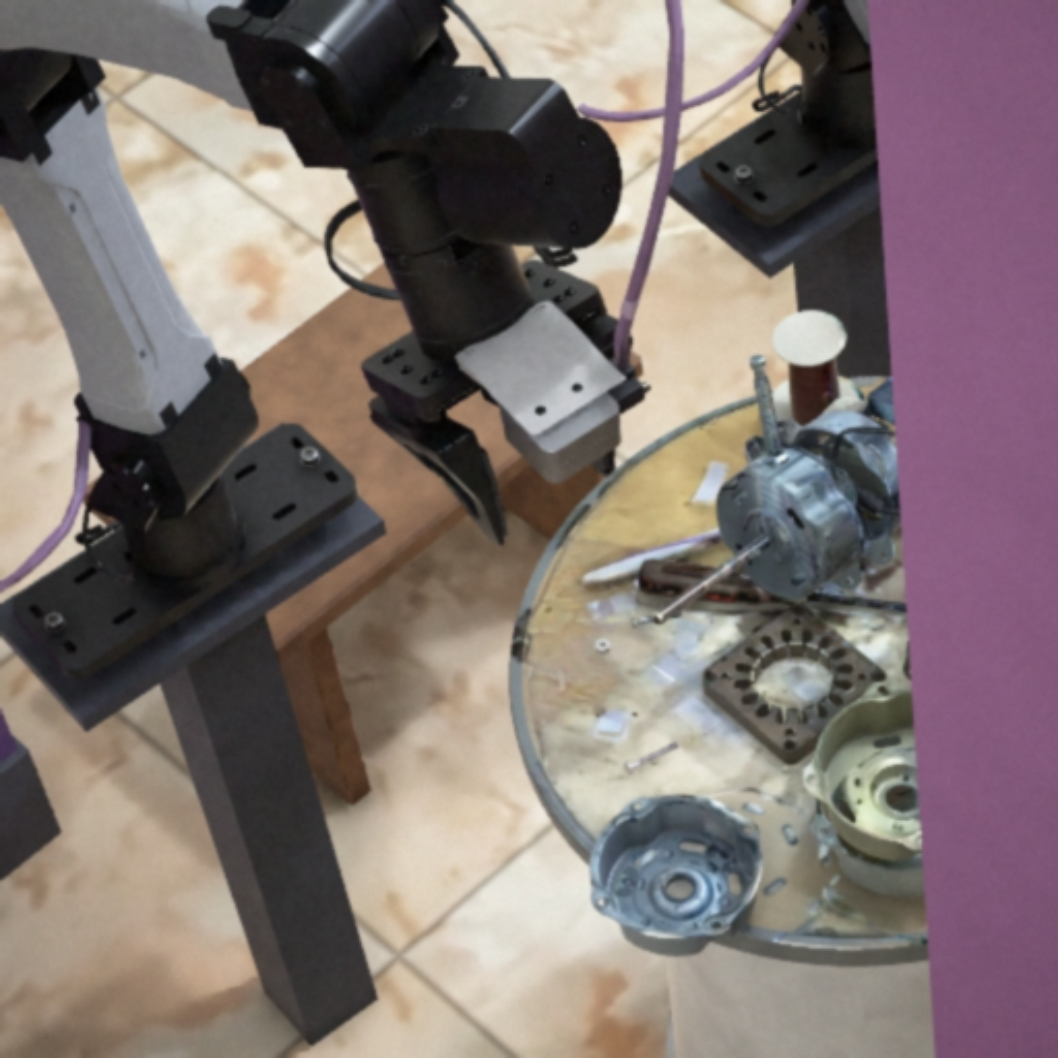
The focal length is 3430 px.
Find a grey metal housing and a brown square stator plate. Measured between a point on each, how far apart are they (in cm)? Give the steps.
Grey metal housing: at (649, 912), depth ≈ 177.9 cm
Brown square stator plate: at (765, 722), depth ≈ 183.3 cm
Offset in the image plane ≈ 11.5 cm
Depth offset = 183.3 - 177.9 = 5.4 cm
Distance = sqrt(offset in the image plane^2 + depth offset^2) = sqrt(11.5^2 + 5.4^2) = 12.7 cm
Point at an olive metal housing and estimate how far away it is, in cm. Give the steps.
Location: (856, 759)
Opposite edges: (855, 700), (865, 852)
Size in the image = sqrt((865 - 855)^2 + (852 - 700)^2) = 152 px
Physical size ≈ 8.1 cm
Depth = focal length * physical size / size in the image = 3430 * 8.1 / 152 = 182.8 cm
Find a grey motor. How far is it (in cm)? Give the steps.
Location: (817, 472)
Opposite edges: (725, 481), (894, 545)
Size in the image = sqrt((894 - 725)^2 + (545 - 481)^2) = 181 px
Physical size ≈ 10.1 cm
Depth = focal length * physical size / size in the image = 3430 * 10.1 / 181 = 191.4 cm
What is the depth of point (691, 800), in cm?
178.9
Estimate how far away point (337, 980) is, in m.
2.275
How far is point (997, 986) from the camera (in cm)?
92.8
